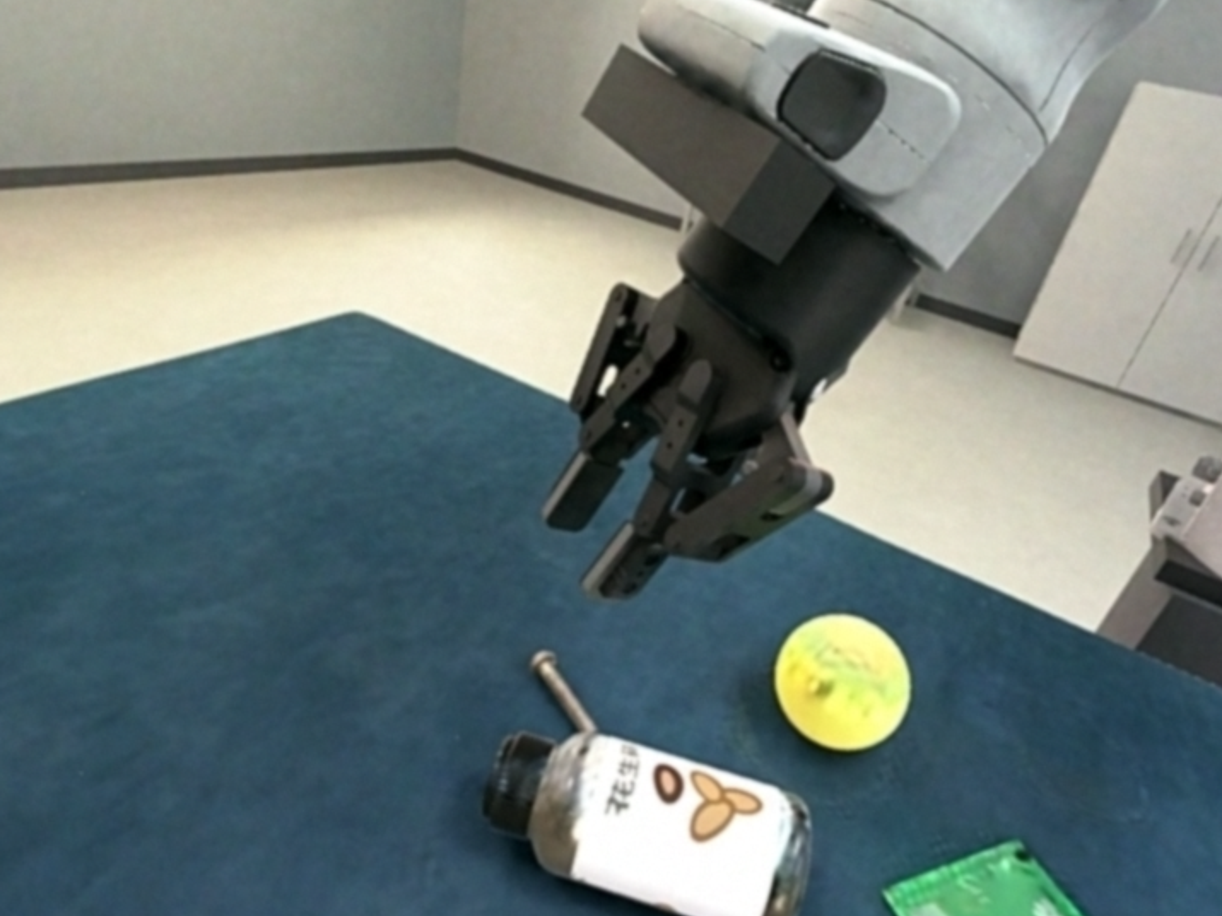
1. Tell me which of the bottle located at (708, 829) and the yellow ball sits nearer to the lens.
the bottle
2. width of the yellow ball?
6.6 centimetres
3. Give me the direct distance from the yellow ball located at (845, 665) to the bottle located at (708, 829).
11.9 centimetres
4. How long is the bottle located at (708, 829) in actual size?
10.7 centimetres
